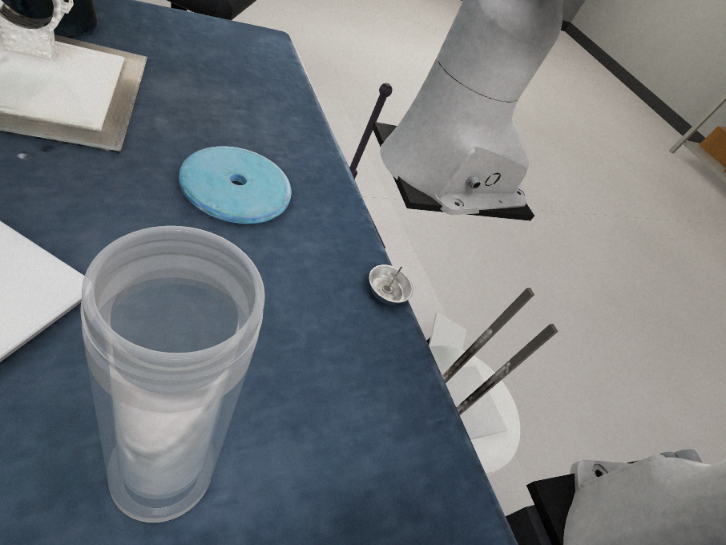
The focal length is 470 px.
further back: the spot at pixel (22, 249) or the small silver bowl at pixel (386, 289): The small silver bowl at pixel (386, 289)
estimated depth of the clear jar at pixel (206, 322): 22 centimeters
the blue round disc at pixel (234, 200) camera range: 47 centimeters
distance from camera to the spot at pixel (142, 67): 57 centimeters
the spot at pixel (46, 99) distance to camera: 46 centimeters
